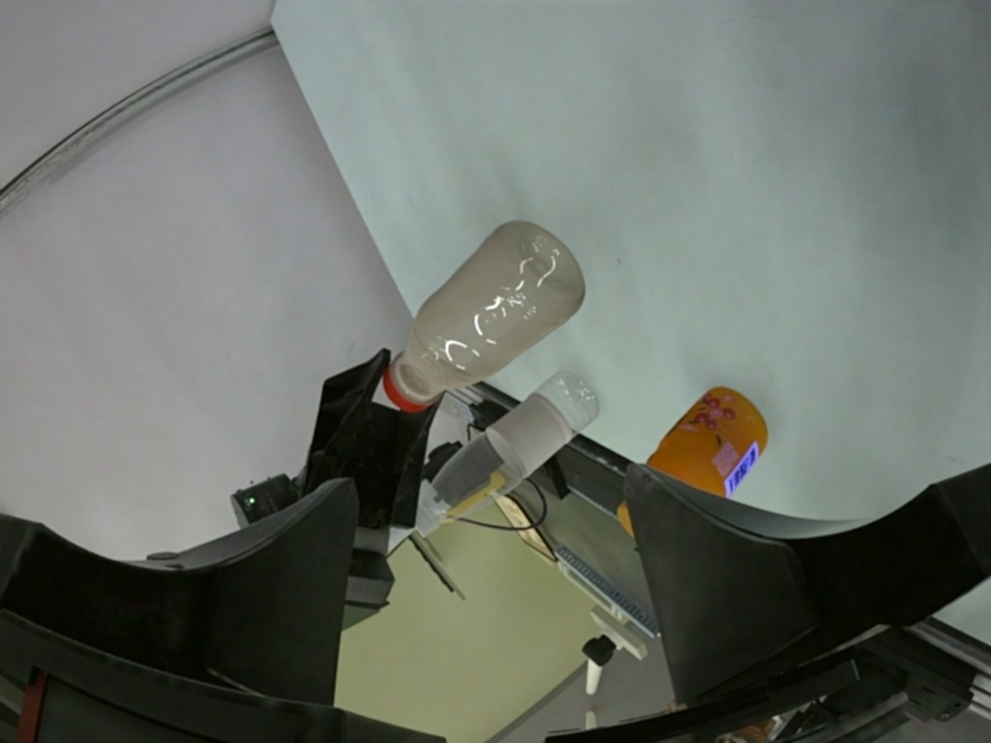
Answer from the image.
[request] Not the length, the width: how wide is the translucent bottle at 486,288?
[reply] about 0.054 m
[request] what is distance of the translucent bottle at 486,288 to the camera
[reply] about 0.212 m
